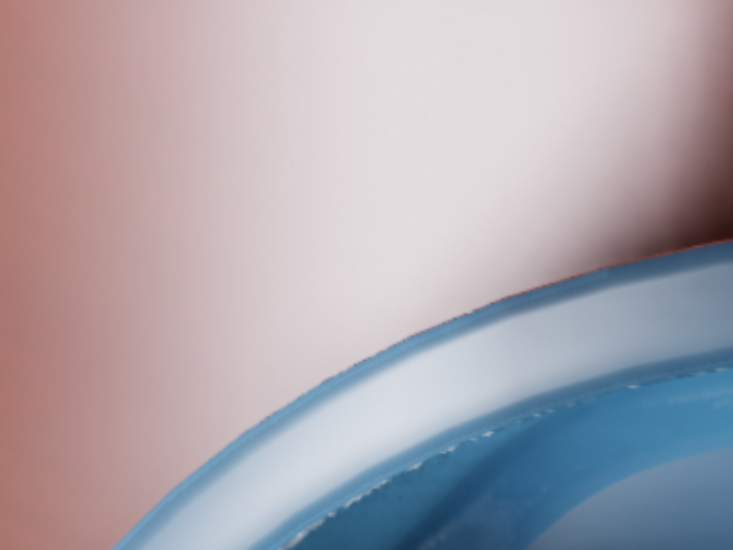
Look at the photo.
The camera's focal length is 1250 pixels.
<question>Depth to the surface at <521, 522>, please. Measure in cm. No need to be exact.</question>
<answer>11</answer>
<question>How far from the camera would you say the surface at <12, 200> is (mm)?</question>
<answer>123</answer>
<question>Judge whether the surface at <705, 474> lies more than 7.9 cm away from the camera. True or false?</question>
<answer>true</answer>
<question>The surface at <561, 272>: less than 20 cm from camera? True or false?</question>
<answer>true</answer>
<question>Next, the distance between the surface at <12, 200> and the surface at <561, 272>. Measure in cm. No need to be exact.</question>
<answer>5</answer>
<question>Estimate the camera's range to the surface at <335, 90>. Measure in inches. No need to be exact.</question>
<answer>4</answer>
